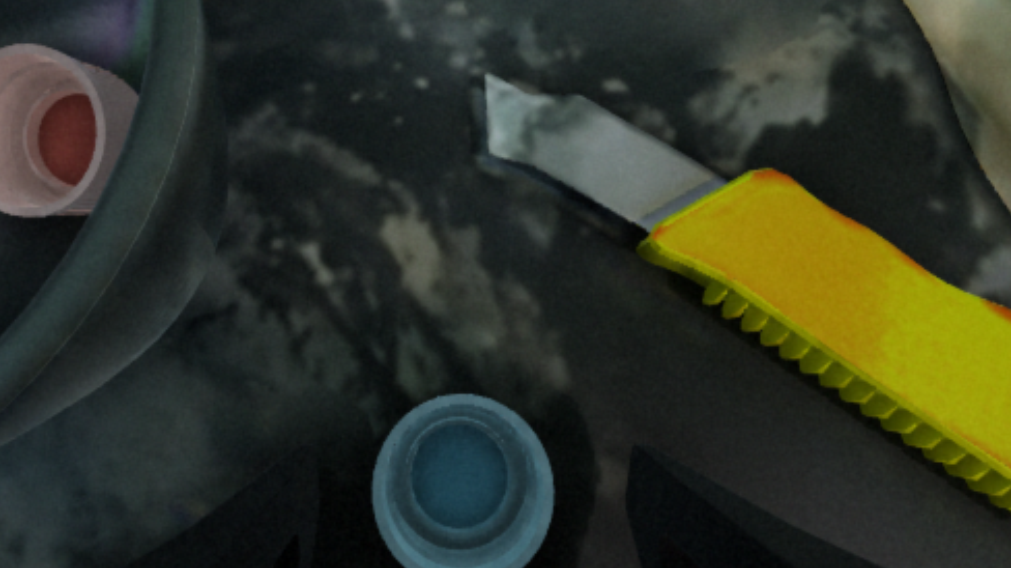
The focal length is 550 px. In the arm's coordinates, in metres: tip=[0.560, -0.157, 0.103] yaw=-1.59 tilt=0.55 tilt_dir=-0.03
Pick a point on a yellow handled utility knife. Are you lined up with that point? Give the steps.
Yellow handled utility knife: pixel (974, 386)
Spot straight below the gripper: (470, 466)
Error right in the image ≈ 0.095 m
Error up in the image ≈ 0.015 m
Image right, in the arm's axes = (cos(yaw), sin(yaw)) = (cos(-1.59), sin(-1.59)) = (-0.019, -1.000)
Image up, in the arm's axes = (-sin(yaw), cos(yaw)) = (1.000, -0.019)
Move = error right × image right + error up × image up = 0.095 × (-0.019, -1.000) + 0.015 × (1.000, -0.019) = (0.013, -0.095) m
Goal = tip + move = (0.560, -0.157) + (0.013, -0.095) = (0.573, -0.252) m
Length of the move = √(0.013² + (-0.095)²) = 0.096 m
Lined up (within 0.02 m)? 0.096 ≥ 0.02, so no
